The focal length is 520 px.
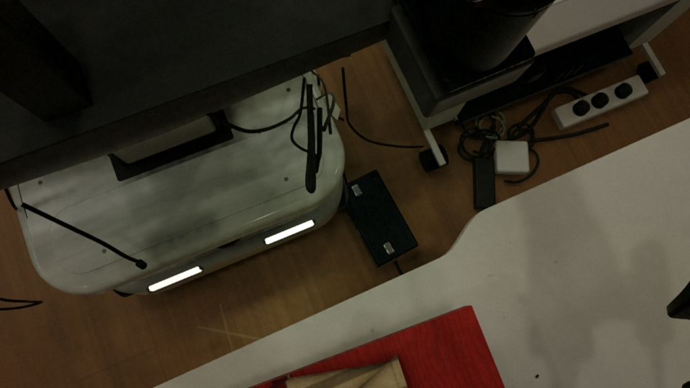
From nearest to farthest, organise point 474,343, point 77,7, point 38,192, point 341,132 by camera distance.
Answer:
point 474,343, point 77,7, point 38,192, point 341,132

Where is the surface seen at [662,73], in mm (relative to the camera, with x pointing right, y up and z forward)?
(804, 304, 1315)

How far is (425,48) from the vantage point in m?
0.398

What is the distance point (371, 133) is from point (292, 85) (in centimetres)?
49.3

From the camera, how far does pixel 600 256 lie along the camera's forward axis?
0.507 metres

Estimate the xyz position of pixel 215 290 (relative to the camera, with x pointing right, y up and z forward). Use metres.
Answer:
(-0.302, -0.227, 1.218)

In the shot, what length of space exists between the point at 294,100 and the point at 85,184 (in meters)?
0.350

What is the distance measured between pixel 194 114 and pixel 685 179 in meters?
0.495

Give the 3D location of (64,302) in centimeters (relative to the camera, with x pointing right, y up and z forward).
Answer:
(-64.8, -25.0, 119.9)

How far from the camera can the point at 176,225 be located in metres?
0.791

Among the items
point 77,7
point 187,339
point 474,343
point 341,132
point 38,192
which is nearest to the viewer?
point 474,343

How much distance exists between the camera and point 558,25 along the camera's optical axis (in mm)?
1017

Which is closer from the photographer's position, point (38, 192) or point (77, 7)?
point (77, 7)

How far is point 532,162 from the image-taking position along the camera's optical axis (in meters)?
1.320

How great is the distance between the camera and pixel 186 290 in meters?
1.215

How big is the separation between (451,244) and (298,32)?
3.048 ft

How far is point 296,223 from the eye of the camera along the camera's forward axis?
1058 mm

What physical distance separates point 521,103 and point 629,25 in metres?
0.307

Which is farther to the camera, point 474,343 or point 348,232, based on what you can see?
point 348,232

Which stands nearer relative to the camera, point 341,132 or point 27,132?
point 27,132

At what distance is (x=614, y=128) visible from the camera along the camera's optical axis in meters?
1.349

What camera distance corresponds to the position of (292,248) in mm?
1247

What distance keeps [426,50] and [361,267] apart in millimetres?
892
